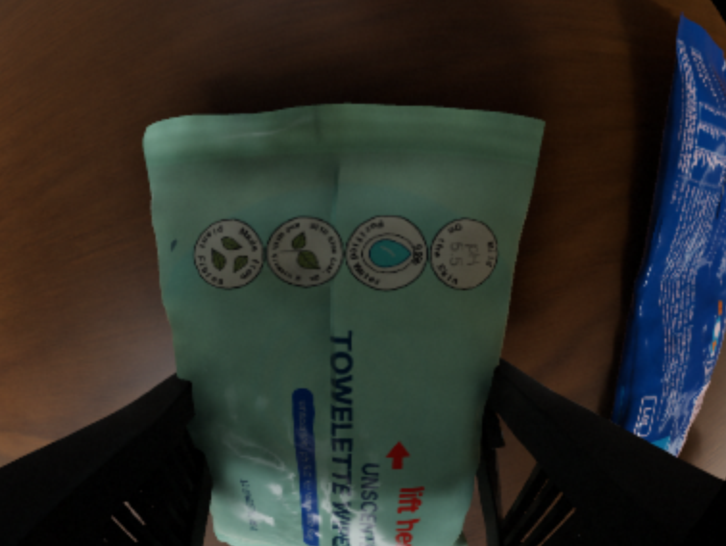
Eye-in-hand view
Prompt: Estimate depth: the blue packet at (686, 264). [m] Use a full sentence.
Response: The blue packet at (686, 264) appears at a camera distance of 0.093m.

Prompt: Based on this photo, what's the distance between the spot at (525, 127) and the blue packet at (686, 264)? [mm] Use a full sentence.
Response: The distance separating the spot at (525, 127) and the blue packet at (686, 264) is roughly 84mm.

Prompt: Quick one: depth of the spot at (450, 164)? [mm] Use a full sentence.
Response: The spot at (450, 164) appears at a camera distance of 72mm.

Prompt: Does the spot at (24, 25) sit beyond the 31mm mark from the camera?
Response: yes

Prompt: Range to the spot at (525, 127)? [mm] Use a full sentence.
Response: Seen from the camera, the spot at (525, 127) lies at a depth of 69mm.

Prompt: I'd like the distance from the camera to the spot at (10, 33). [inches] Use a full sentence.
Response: The depth of the spot at (10, 33) is 2.8in.

